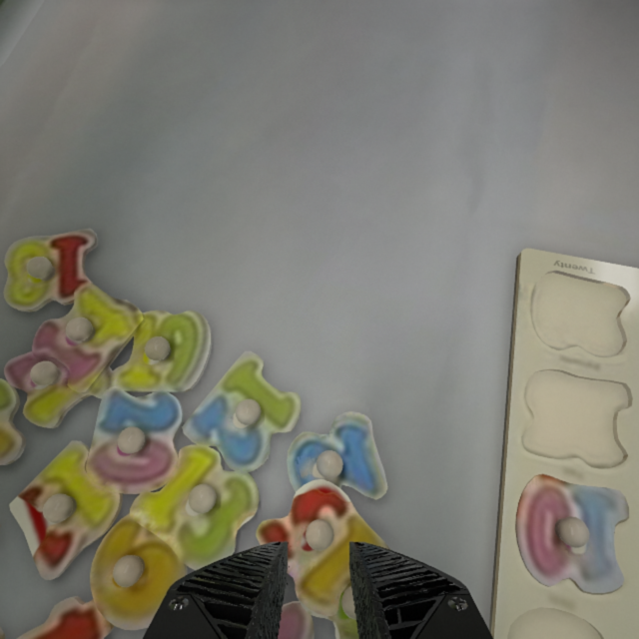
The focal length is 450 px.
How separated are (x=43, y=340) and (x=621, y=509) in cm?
27.6

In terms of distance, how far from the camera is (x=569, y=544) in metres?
0.181

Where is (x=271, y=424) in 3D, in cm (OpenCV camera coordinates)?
(-2.3, 4.9, 20.8)

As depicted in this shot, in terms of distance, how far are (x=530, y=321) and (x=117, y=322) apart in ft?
0.673

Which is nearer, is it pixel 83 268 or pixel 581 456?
pixel 581 456

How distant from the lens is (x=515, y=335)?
8.60 inches

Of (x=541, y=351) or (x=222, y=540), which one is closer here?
(x=222, y=540)

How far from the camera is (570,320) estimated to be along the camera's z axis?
224 mm

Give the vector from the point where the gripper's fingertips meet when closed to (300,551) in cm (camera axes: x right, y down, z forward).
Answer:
(-0.8, 1.1, 2.3)

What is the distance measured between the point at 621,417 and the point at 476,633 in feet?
0.491

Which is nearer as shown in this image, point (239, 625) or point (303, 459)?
point (239, 625)

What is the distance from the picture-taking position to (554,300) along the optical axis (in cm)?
22.8

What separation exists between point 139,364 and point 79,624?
0.109 m

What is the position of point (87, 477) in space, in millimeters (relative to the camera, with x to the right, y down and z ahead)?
(-105, 71, 201)

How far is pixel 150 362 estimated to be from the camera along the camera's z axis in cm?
21.8

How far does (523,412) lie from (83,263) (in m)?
0.235

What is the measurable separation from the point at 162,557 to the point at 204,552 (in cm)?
1.9

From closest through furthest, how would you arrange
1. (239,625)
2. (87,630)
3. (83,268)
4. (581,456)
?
(239,625), (87,630), (581,456), (83,268)

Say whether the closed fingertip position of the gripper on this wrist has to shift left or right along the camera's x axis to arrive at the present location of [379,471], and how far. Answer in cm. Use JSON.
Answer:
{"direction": "right", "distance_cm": 2.8}

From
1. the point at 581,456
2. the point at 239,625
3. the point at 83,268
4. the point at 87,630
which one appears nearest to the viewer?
the point at 239,625

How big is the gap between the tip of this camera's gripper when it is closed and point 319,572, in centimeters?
2.8

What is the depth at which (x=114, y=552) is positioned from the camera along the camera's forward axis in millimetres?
191

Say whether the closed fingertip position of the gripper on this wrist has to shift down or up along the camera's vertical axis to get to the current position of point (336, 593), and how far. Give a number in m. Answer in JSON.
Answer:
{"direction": "down", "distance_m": 0.026}

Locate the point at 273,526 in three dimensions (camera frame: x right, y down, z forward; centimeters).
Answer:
(-2.0, 8.9, 19.1)

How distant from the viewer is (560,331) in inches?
8.75

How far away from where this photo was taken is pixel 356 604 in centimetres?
14.0

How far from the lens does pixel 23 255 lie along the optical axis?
23.8cm
